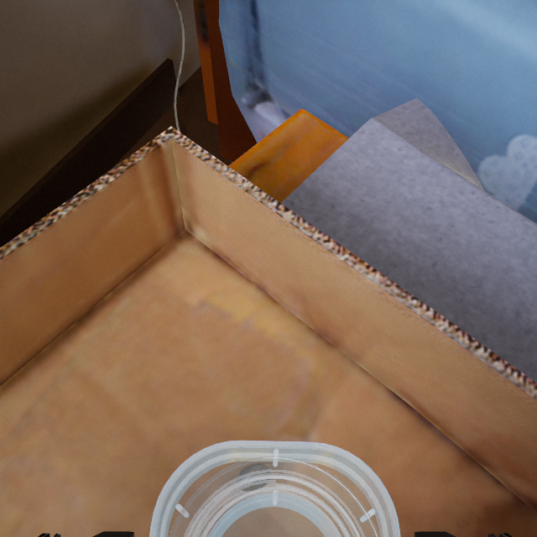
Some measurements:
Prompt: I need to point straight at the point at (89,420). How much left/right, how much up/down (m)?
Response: Correction is 0.070 m left and 0.015 m up.

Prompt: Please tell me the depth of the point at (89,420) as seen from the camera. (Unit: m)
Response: It's 0.208 m away.

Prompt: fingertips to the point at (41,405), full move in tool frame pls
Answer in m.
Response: Move the gripper 0.090 m left, 0.020 m up and 0.034 m forward.

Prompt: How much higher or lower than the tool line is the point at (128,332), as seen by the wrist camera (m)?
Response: Just 0.043 m up.

